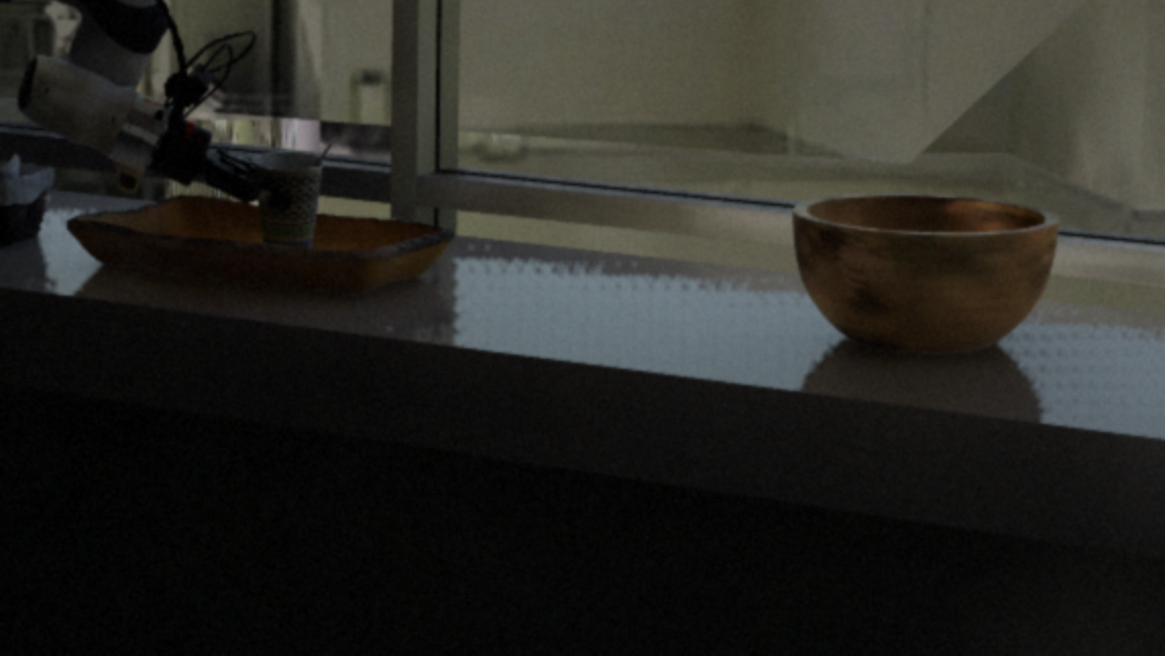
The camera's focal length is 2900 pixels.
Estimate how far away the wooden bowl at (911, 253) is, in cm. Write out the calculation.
Actual size ≈ 27.5 cm
Edge pixels: (798, 267), (1048, 280)
Size in pixels = sqrt((1048 - 798)^2 + (280 - 267)^2) = 250 px
Distance from the camera = focal length * actual size / size in pixels = 2900 * 27.5 / 250 = 319.0 cm
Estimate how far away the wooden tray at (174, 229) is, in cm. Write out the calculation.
Actual size ≈ 46.4 cm
Edge pixels: (67, 223), (437, 260)
Size in pixels = sqrt((437 - 67)^2 + (260 - 223)^2) = 372 px
Distance from the camera = focal length * actual size / size in pixels = 2900 * 46.4 / 372 = 361.7 cm
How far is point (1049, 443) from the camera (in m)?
2.851
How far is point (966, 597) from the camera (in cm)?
353.3
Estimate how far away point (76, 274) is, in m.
3.552
